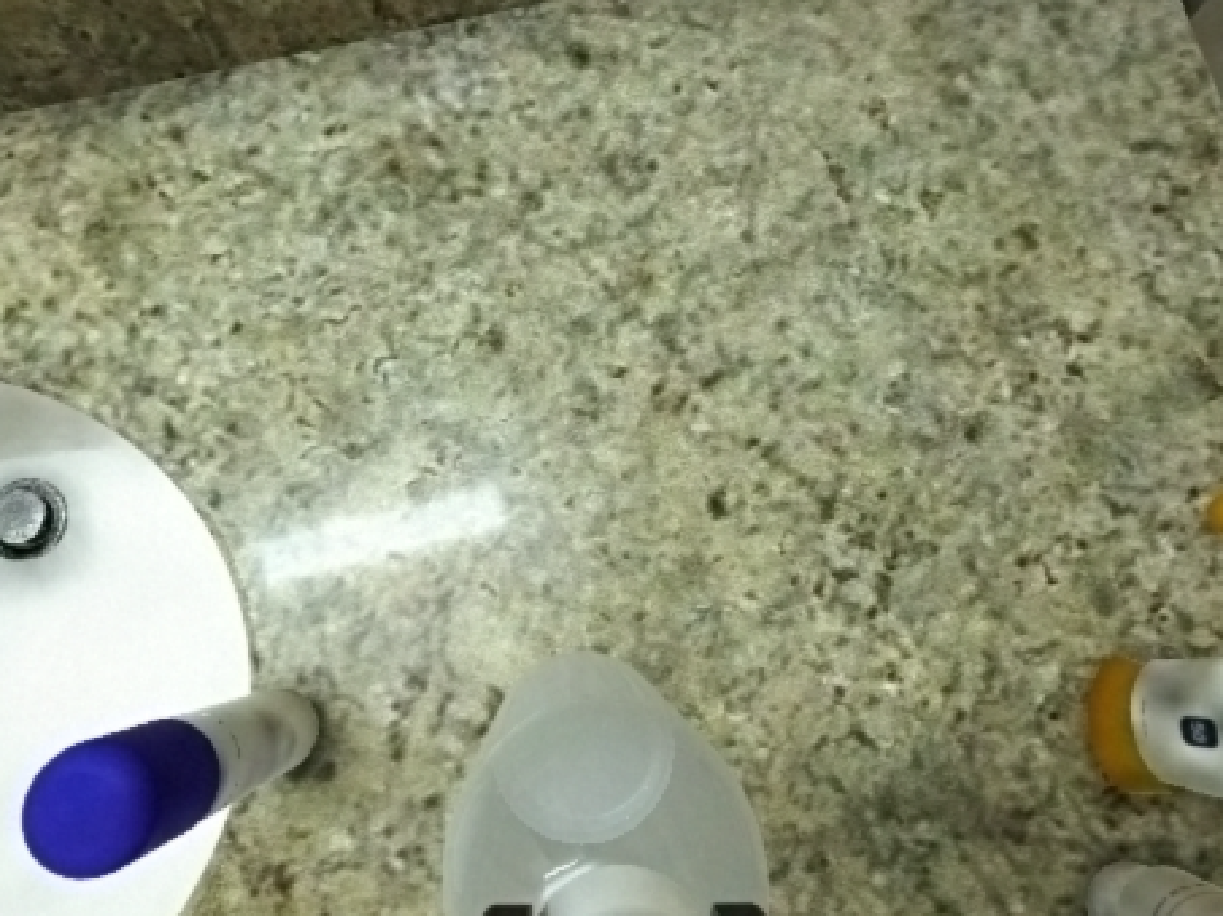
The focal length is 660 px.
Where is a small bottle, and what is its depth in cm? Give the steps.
Location: (249, 744)
Endpoints: (235, 697), (264, 782)
Span in the image = sqrt((264 - 235)^2 + (782 - 697)^2) = 90 px
True span: about 3.4 cm
Depth = focal length * true span / span in the image = 660 * 3.4 / 90 = 24.9 cm
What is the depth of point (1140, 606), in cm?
29.8
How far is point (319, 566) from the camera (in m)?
0.301
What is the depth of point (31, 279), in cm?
32.0
